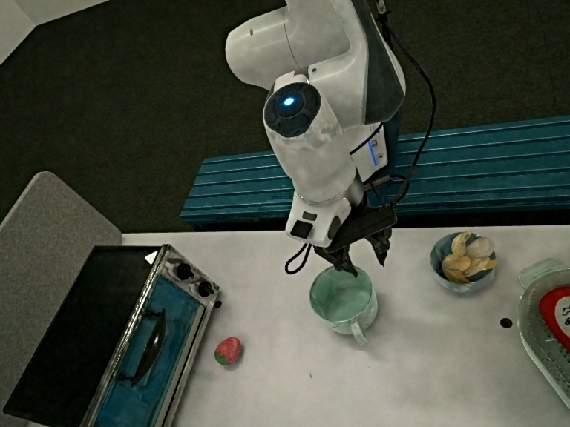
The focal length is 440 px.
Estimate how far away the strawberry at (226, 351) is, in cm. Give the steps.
Physical size ~ 6.1 cm
Endpoints: (217, 361), (238, 340)
Apparent size = sqrt((238 - 217)**2 + (361 - 340)**2) = 30 px
Depth = focal length * physical size / apparent size = 440 * 6.1 / 30 = 89.5 cm
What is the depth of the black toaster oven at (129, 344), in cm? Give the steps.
Physical size ~ 30.2 cm
Endpoints: (54, 317), (191, 366)
Apparent size = sqrt((191 - 54)**2 + (366 - 317)**2) = 145 px
Depth = focal length * physical size / apparent size = 440 * 30.2 / 145 = 91.6 cm
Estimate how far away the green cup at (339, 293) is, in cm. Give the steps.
Physical size ~ 13.7 cm
Endpoints: (314, 280), (376, 314)
Apparent size = sqrt((376 - 314)**2 + (314 - 280)**2) = 71 px
Depth = focal length * physical size / apparent size = 440 * 13.7 / 71 = 84.9 cm
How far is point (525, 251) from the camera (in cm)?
82.9
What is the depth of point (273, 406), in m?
0.838
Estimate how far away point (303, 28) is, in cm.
70.1
